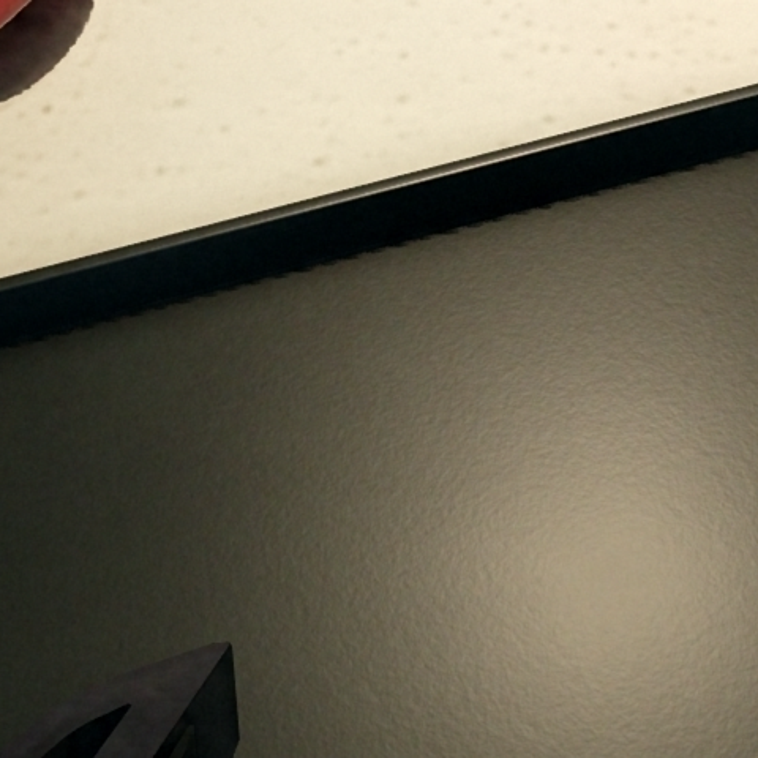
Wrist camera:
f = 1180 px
### Sideways move to line up with the surface at (185, 90), please.
Left by 90 mm

### how much distance between gripper fingers and the surface at (242, 664)
160 mm

### At what distance from the camera does the surface at (185, 90) appear?
294 mm

